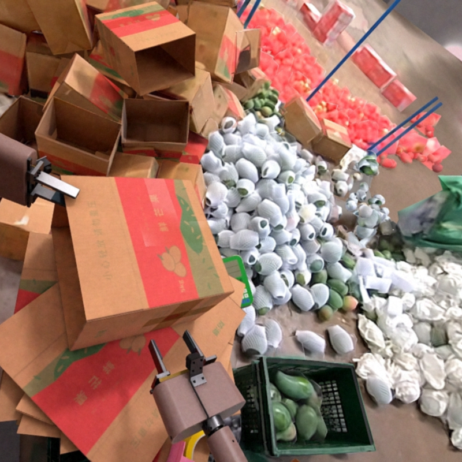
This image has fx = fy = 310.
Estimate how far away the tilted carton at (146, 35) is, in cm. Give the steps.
True size ≈ 35.8 cm
Edges: (137, 5), (163, 87)
Size in the image = sqrt((163 - 137)^2 + (87 - 5)^2) = 86 px
Depth = focal length * true size / size in the image = 310 * 35.8 / 86 = 129.0 cm
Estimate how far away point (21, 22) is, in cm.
154.6
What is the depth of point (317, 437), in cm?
145.6
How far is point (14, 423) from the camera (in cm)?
112.0
